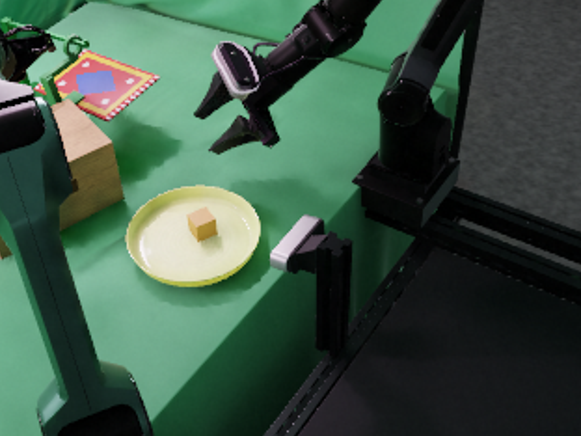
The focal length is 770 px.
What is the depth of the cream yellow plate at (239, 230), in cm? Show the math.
Real size ≈ 18.1 cm
Edges: (127, 236), (258, 236)
Size in the image = 258 - 127 = 131 px
Depth = focal length * real size / size in the image = 770 * 18.1 / 131 = 106.4 cm
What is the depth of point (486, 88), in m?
2.518
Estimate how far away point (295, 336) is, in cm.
110.0
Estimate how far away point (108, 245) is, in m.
1.084
